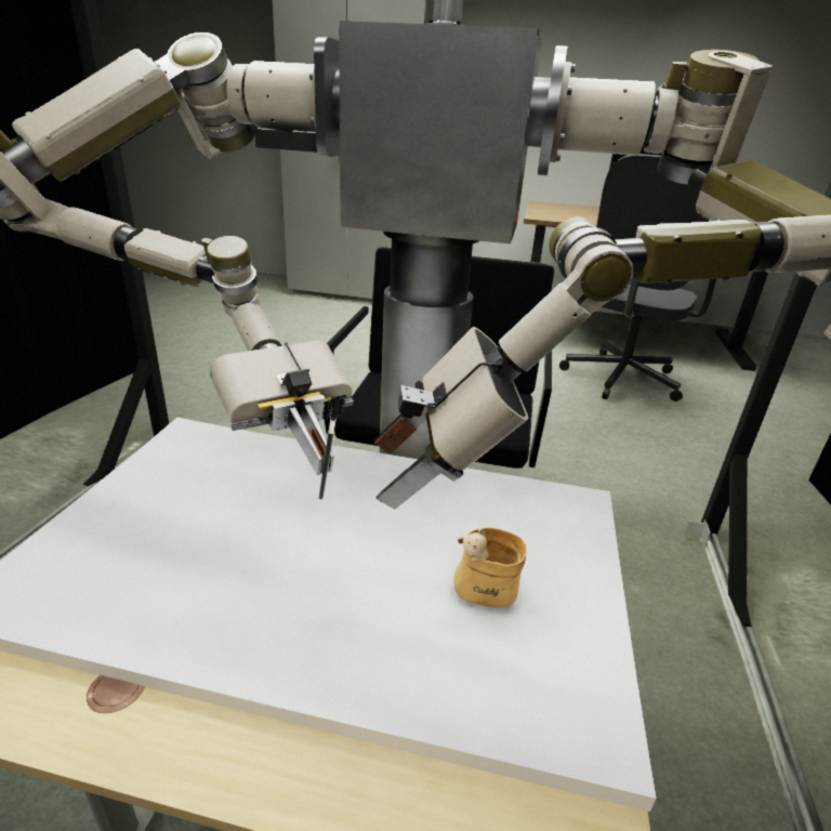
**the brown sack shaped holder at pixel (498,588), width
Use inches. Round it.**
3 inches.

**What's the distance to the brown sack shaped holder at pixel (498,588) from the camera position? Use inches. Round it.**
27 inches.

